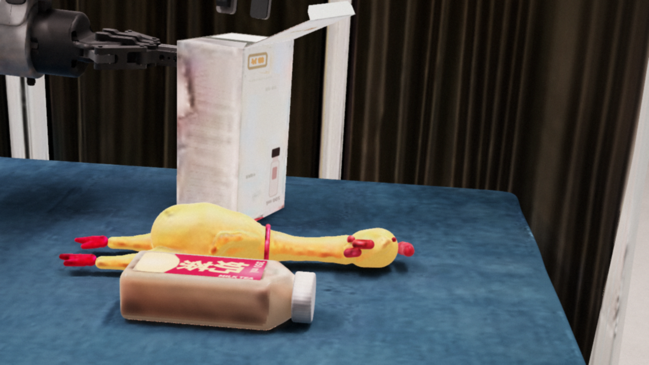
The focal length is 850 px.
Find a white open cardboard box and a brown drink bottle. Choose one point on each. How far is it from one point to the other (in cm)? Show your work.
White open cardboard box: pixel (235, 109), depth ≈ 89.6 cm
Brown drink bottle: pixel (152, 296), depth ≈ 70.9 cm
Gap in the image plane ≈ 17.8 cm
Depth gap = 89.6 - 70.9 = 18.7 cm
Straight-line distance = √(gap in the image plane² + depth gap²) = √(17.8² + 18.7²) = 25.8 cm
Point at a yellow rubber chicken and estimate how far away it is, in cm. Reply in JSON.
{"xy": [242, 238], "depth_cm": 80.7}
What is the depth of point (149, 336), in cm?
69.8
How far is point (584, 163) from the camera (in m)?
1.08
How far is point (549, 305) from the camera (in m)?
0.79
